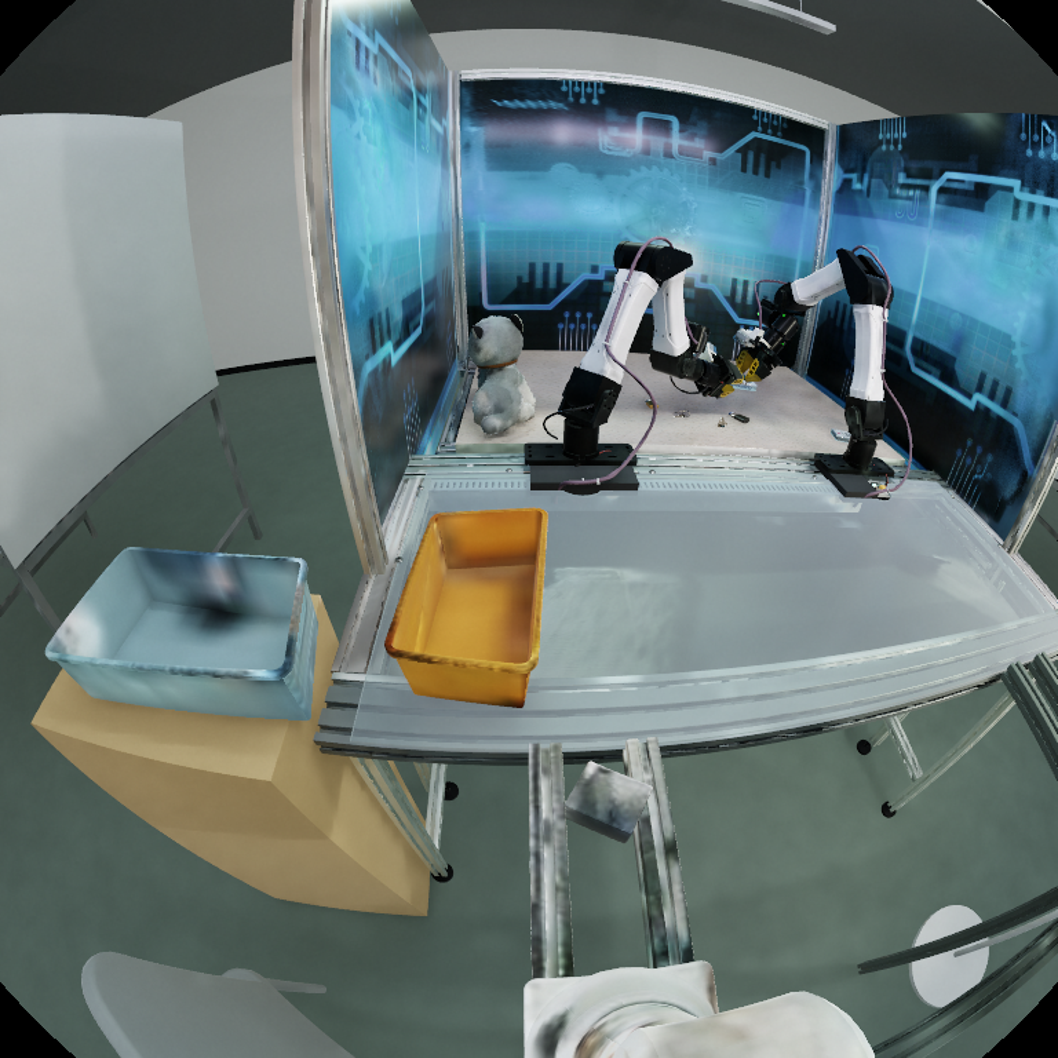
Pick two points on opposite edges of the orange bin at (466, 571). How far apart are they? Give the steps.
Physical span ≈ 14.2 cm
Edges: (401, 595), (542, 609)
Span in pixels = √((542 − 401)² + (609 − 595)²) = 142 px
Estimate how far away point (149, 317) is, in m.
1.063
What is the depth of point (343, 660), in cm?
51.0
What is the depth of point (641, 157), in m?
1.122
